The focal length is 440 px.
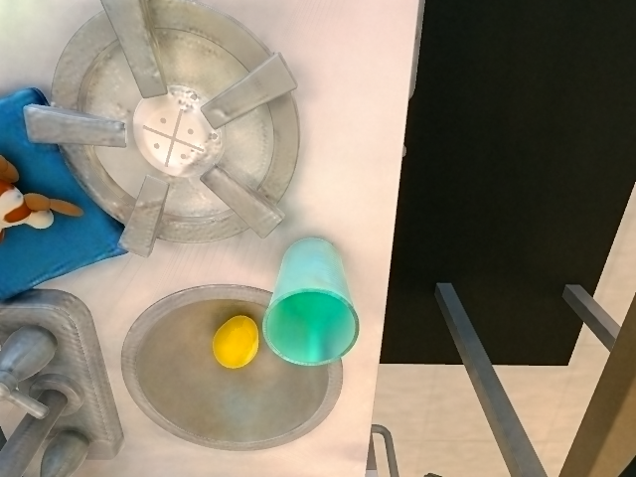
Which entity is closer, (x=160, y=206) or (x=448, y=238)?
(x=160, y=206)

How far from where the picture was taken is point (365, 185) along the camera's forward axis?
0.259 meters

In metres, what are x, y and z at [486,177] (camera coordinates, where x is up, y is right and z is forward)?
(0.108, 0.298, 0.778)

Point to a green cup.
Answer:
[321,325]

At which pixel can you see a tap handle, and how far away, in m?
(65, 462), 0.313 m

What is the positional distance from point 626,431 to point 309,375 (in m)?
0.217

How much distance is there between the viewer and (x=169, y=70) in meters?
0.227

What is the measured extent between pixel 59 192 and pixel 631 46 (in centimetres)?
81.3

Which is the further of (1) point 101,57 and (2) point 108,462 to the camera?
(2) point 108,462

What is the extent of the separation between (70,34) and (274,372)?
0.945 feet

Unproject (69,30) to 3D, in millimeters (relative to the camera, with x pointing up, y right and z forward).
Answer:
(104, -125, 221)

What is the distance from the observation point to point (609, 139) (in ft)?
2.456

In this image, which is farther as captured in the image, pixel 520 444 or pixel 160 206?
pixel 520 444

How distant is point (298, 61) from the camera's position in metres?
0.228

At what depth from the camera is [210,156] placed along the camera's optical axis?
0.784ft

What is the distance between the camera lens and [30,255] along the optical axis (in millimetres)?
270

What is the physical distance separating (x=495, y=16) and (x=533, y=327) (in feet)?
2.024

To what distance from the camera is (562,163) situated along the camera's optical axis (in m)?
0.767

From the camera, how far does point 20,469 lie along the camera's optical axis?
0.848 ft
